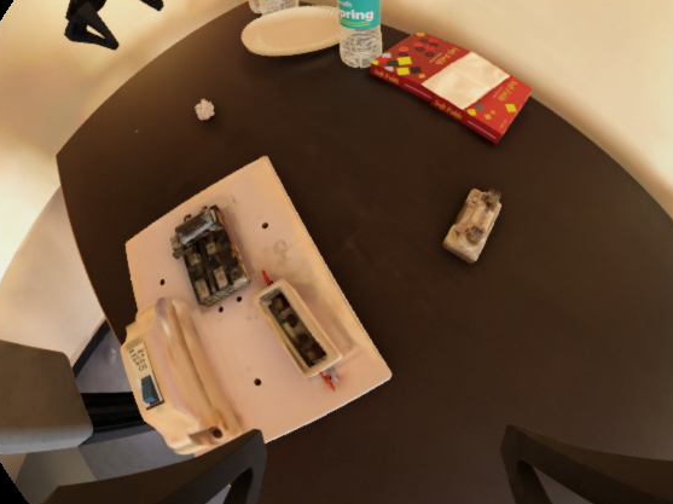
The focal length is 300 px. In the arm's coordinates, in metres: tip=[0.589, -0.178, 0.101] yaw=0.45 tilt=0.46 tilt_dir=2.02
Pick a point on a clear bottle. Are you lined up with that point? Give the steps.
Clear bottle: pixel (365, 40)
Going straight down, the gripper lands at: (376, 392)
Error right in the picture ≈ -0.014 m
Error up in the picture ≈ 0.420 m
Picture right, in the arm's axes = (cos(yaw), sin(yaw)) = (cos(0.45), sin(0.45)) = (0.900, 0.435)
Picture up, in the arm's axes = (-sin(yaw), cos(yaw)) = (-0.435, 0.900)
Move = error right × picture right + error up × picture up = -0.014 × (0.900, 0.435) + 0.420 × (-0.435, 0.900) = (-0.195, 0.372) m
New position = tip + move = (0.589, -0.178) + (-0.195, 0.372) = (0.394, 0.194) m
Distance to move = √((-0.195)² + 0.372²) = 0.420 m
Lined up (within 0.02 m)? 0.420 ≥ 0.02, so no
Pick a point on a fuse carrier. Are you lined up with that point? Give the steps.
Fuse carrier: pixel (483, 210)
Going straight down, the gripper lands at: (376, 392)
Error right in the picture ≈ 0.108 m
Error up in the picture ≈ 0.170 m
Picture right, in the arm's axes = (cos(yaw), sin(yaw)) = (cos(0.45), sin(0.45)) = (0.900, 0.435)
Picture up, in the arm's axes = (-sin(yaw), cos(yaw)) = (-0.435, 0.900)
Move = error right × picture right + error up × picture up = 0.108 × (0.900, 0.435) + 0.170 × (-0.435, 0.900) = (0.023, 0.200) m
New position = tip + move = (0.589, -0.178) + (0.023, 0.200) = (0.612, 0.022) m
Distance to move = √(0.023² + 0.200²) = 0.201 m
Lined up (within 0.02 m)? 0.201 ≥ 0.02, so no
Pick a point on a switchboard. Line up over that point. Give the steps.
Switchboard: pixel (268, 359)
Going straight down, the gripper lands at: (376, 392)
Error right in the picture ≈ -0.085 m
Error up in the picture ≈ 0.028 m
Picture right, in the arm's axes = (cos(yaw), sin(yaw)) = (cos(0.45), sin(0.45)) = (0.900, 0.435)
Picture up, in the arm's axes = (-sin(yaw), cos(yaw)) = (-0.435, 0.900)
Move = error right × picture right + error up × picture up = -0.085 × (0.900, 0.435) + 0.028 × (-0.435, 0.900) = (-0.089, -0.012) m
New position = tip + move = (0.589, -0.178) + (-0.089, -0.012) = (0.500, -0.190) m
Distance to move = √((-0.089)² + (-0.012)²) = 0.090 m
Lined up to begin with (within 0.02 m)? 0.090 ≥ 0.02, so no
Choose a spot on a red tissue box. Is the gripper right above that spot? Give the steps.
Red tissue box: pixel (415, 64)
Going straight down, the gripper lands at: (376, 392)
Error right in the picture ≈ 0.057 m
Error up in the picture ≈ 0.408 m
Picture right, in the arm's axes = (cos(yaw), sin(yaw)) = (cos(0.45), sin(0.45)) = (0.900, 0.435)
Picture up, in the arm's axes = (-sin(yaw), cos(yaw)) = (-0.435, 0.900)
Move = error right × picture right + error up × picture up = 0.057 × (0.900, 0.435) + 0.408 × (-0.435, 0.900) = (-0.126, 0.392) m
New position = tip + move = (0.589, -0.178) + (-0.126, 0.392) = (0.463, 0.214) m
Distance to move = √((-0.126)² + 0.392²) = 0.412 m
Lined up (within 0.02 m)? 0.412 ≥ 0.02, so no
